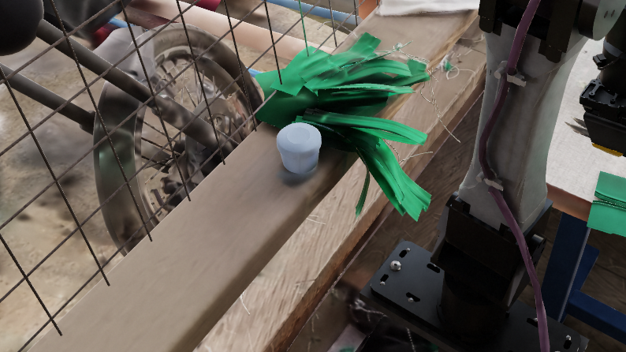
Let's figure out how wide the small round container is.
Approx. 4.4 centimetres

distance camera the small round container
Approx. 75.2 centimetres

